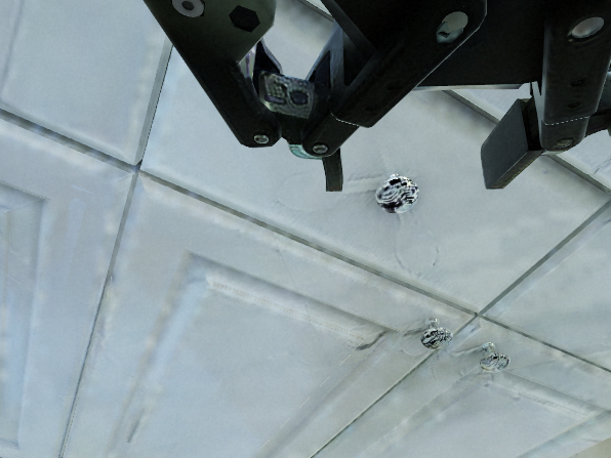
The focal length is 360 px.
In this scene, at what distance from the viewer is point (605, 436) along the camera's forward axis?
492mm

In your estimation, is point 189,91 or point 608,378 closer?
point 189,91

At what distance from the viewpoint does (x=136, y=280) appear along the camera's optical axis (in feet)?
1.16

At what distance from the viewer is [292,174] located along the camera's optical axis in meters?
0.28

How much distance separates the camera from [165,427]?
0.52 m

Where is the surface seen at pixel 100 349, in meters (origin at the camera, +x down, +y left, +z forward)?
(0.134, 0.226, 0.422)

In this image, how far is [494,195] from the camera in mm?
275

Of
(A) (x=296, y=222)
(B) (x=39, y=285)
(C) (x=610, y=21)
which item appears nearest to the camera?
(C) (x=610, y=21)

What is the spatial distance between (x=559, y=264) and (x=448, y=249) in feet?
0.34

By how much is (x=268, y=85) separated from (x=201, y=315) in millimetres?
312

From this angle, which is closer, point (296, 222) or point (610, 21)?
point (610, 21)

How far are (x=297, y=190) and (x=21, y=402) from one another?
1.654 ft

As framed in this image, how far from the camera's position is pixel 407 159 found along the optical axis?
263 mm

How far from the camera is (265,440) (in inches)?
21.02

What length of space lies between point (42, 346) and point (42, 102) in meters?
0.29

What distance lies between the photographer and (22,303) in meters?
0.39

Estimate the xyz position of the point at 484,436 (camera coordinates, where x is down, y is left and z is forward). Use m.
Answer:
(0.298, -0.258, 0.507)
